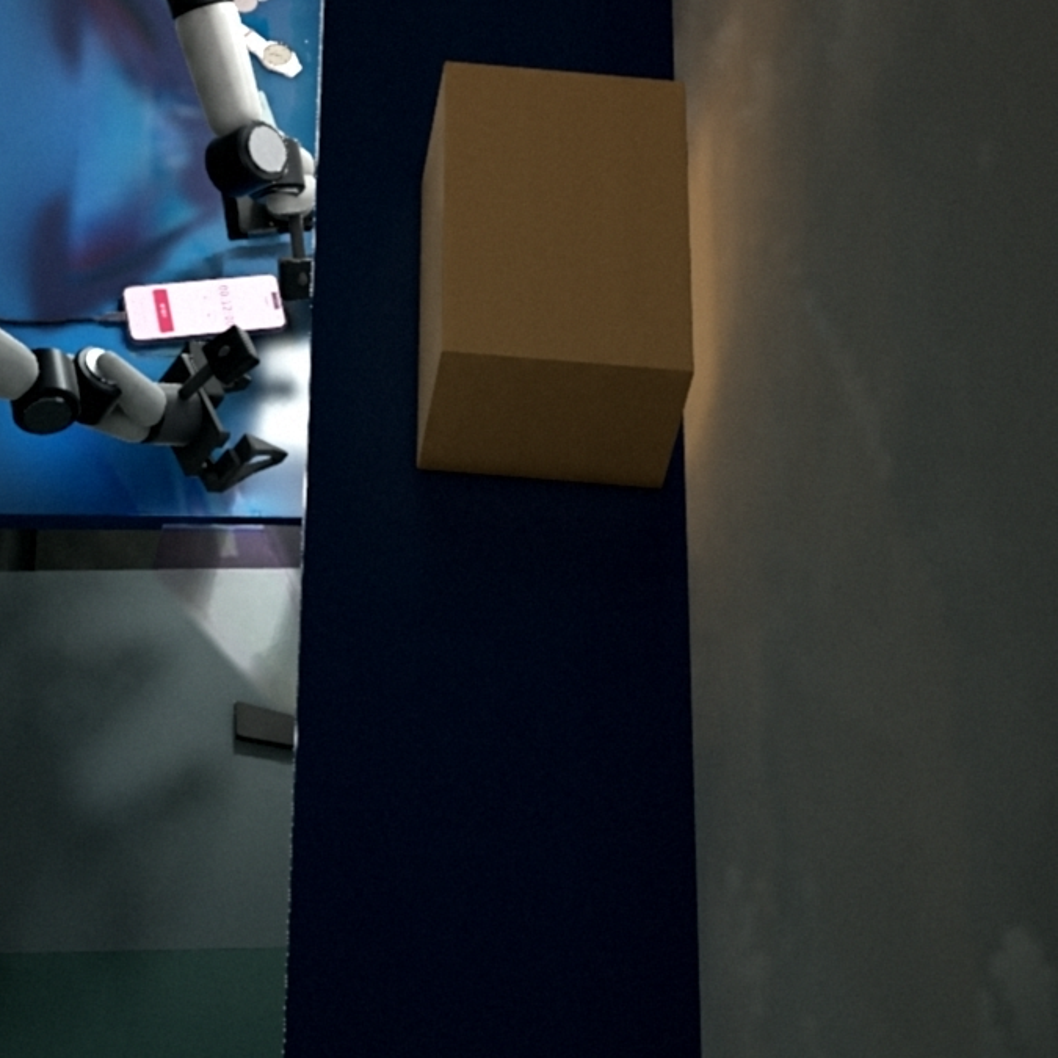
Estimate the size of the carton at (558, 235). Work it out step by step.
Real size ≈ 33.8 cm
Edge pixels: (554, 479), (561, 72)
Size in the image = √((561 - 554)² + (479 - 72)²) = 407 px
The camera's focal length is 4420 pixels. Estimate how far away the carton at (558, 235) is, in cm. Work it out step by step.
Distance from the camera = focal length × real size / size in the image = 4420 × 33.8 / 407 = 367.1 cm
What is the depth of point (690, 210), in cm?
369.7
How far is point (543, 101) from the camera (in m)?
3.617
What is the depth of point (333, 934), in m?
3.316
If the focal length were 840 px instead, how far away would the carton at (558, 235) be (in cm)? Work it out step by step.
Distance from the camera = focal length × real size / size in the image = 840 × 33.8 / 407 = 69.8 cm
